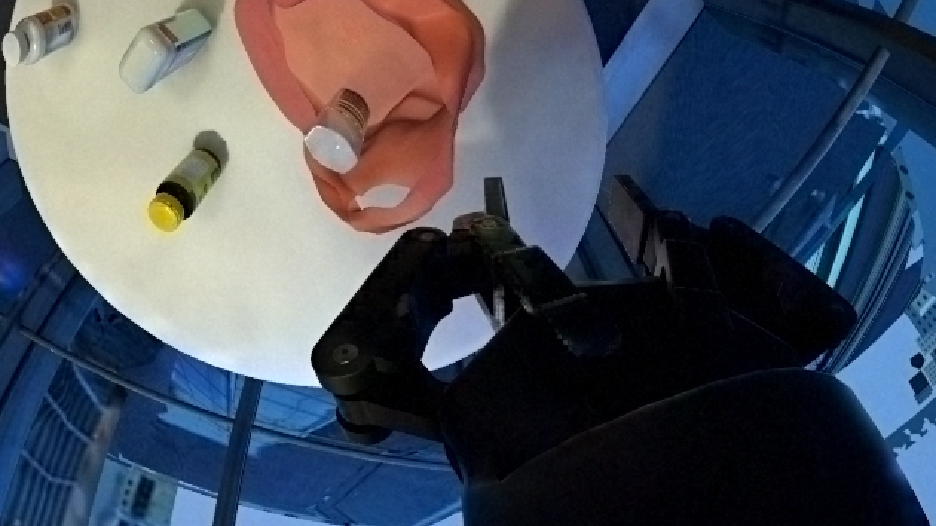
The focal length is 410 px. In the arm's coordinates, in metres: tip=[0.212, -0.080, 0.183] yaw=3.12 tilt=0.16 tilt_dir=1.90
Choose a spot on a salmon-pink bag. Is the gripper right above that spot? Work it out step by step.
Salmon-pink bag: at (286, 11)
Going straight down, the gripper lands at: (490, 51)
Error right in the picture: about -0.192 m
Error up in the picture: about 0.067 m
Picture right, in the arm's axes = (cos(yaw), sin(yaw)) = (cos(3.12), sin(3.12)) = (-1.000, 0.022)
Picture up, in the arm's axes = (-sin(yaw), cos(yaw)) = (-0.022, -1.000)
Move = error right * picture right + error up * picture up = -0.192 * (-1.000, 0.022) + 0.067 * (-0.022, -1.000) = (0.191, -0.071) m
New position = tip + move = (0.212, -0.080) + (0.191, -0.071) = (0.403, -0.151) m
Length of the move = sqrt(0.191^2 + (-0.071)^2) = 0.204 m
Lined up (within 0.02 m)? 0.204 >= 0.02, so no
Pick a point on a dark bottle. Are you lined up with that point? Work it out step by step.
Dark bottle: at (189, 190)
Going straight down, the gripper lands at: (490, 51)
Error right in the picture: about -0.319 m
Error up in the picture: about -0.077 m
Picture right, in the arm's axes = (cos(yaw), sin(yaw)) = (cos(3.12), sin(3.12)) = (-1.000, 0.022)
Picture up, in the arm's axes = (-sin(yaw), cos(yaw)) = (-0.022, -1.000)
Move = error right * picture right + error up * picture up = -0.319 * (-1.000, 0.022) + (-0.077) * (-0.022, -1.000) = (0.321, 0.070) m
New position = tip + move = (0.212, -0.080) + (0.321, 0.070) = (0.533, -0.010) m
Length of the move = sqrt(0.321^2 + 0.070^2) = 0.329 m
Lined up (within 0.02 m)? 0.329 >= 0.02, so no
